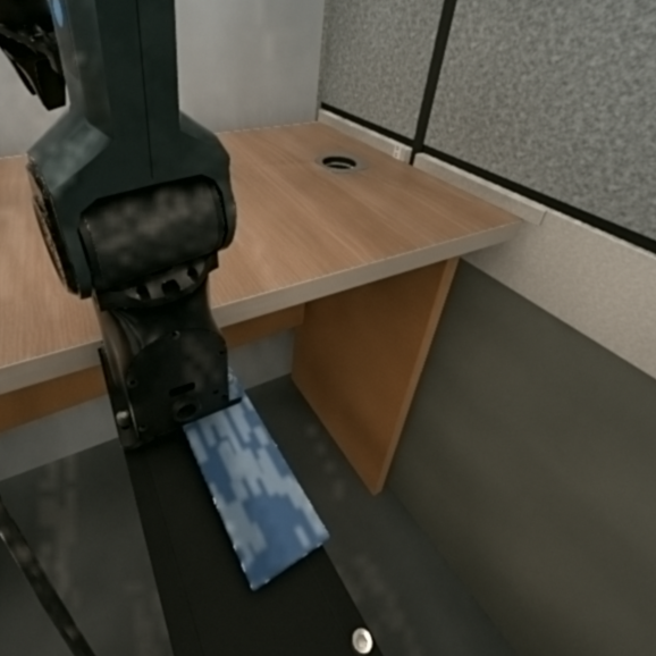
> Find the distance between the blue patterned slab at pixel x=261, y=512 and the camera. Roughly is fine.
25 centimetres.
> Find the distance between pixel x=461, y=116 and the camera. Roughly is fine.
54 centimetres.
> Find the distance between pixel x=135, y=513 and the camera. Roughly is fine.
95 centimetres.
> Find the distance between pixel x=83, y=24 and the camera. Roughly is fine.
12 centimetres.
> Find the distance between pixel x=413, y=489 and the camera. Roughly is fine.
99 centimetres.
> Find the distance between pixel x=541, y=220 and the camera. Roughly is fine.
51 centimetres.
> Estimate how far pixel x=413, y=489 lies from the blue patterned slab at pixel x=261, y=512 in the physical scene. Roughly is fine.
81 centimetres.
